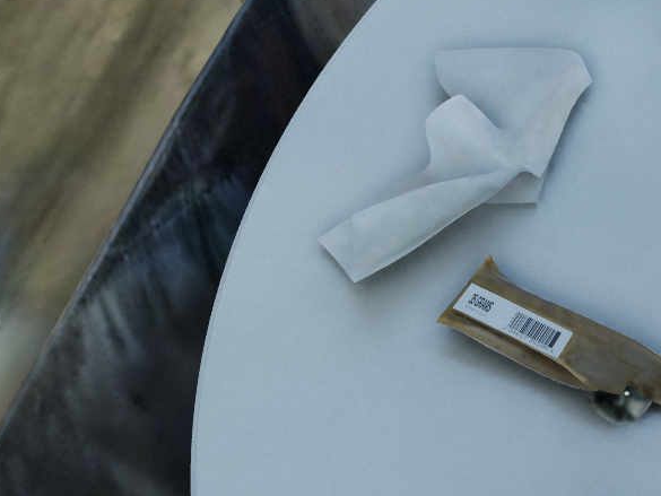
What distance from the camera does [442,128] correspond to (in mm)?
1395

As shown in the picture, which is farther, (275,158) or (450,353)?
(275,158)

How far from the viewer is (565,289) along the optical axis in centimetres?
135.9

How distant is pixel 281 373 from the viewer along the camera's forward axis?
1402 mm

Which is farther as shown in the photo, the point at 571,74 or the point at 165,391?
the point at 165,391

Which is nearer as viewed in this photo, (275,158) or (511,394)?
(511,394)

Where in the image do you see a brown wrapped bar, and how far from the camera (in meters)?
(590, 367), 1.310 meters

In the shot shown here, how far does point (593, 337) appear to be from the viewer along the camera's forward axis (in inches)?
51.92

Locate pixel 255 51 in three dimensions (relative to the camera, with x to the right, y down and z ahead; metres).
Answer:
(-0.054, -0.144, 1.942)

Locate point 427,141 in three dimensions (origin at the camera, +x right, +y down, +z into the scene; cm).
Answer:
(5.2, -5.7, 143.2)

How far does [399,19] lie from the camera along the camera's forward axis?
4.843 ft

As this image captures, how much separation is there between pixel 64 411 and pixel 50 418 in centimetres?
1.4

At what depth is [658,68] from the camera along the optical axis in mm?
1397

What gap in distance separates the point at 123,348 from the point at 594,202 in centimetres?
59.7

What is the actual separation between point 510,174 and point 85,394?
23.22 inches

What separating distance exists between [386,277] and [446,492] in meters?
0.131

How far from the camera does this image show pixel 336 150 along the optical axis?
1453mm

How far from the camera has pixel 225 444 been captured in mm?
1395

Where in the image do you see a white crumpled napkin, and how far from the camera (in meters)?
(506, 154), 1.397 meters
